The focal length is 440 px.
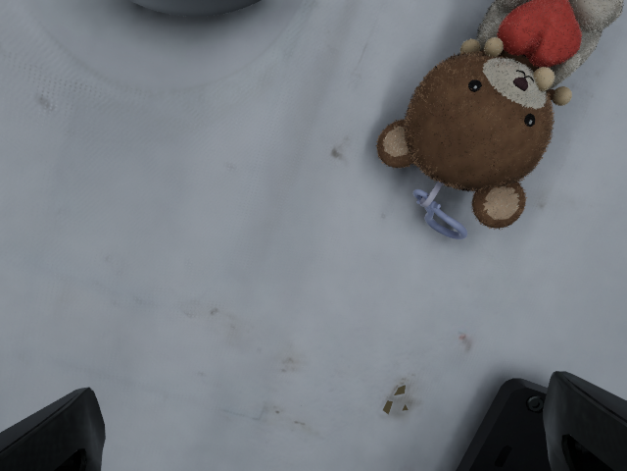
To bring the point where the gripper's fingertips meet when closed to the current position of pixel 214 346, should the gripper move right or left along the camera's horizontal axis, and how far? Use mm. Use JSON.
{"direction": "left", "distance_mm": 60}

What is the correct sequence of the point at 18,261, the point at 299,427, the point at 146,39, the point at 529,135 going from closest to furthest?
the point at 529,135 → the point at 146,39 → the point at 18,261 → the point at 299,427

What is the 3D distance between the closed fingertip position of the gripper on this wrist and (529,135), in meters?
0.14

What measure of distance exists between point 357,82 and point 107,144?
13.6 cm

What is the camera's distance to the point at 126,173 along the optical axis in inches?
9.29

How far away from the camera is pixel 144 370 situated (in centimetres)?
26.1

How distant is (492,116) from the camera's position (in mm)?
179

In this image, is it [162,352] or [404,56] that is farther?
[162,352]

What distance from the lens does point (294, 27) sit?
223mm

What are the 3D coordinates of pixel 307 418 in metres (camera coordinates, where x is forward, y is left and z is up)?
(0.271, 0.004, -0.113)

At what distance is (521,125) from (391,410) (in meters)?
0.18

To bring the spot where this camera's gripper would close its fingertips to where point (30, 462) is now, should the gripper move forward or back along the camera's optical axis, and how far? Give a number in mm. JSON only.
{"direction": "back", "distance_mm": 21}

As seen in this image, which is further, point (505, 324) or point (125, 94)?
point (505, 324)

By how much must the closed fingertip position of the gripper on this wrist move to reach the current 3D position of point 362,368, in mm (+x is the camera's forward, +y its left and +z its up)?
(171, -29, -43)

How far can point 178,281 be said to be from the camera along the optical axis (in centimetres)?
25.0

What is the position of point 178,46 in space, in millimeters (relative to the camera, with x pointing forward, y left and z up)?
(223, 68, 96)

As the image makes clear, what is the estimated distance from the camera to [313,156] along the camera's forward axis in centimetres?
23.7

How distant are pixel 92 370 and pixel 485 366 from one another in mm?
235

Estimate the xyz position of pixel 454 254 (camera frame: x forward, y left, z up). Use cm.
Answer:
(25.1, -8.0, -1.1)

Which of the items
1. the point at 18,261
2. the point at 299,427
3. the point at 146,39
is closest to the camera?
the point at 146,39

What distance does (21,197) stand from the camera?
0.24 meters

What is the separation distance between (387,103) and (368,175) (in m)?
0.04

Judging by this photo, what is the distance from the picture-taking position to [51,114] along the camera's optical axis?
229 mm

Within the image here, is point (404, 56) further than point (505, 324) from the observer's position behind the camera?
No

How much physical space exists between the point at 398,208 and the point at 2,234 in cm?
21.8

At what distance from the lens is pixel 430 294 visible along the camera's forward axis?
0.839ft
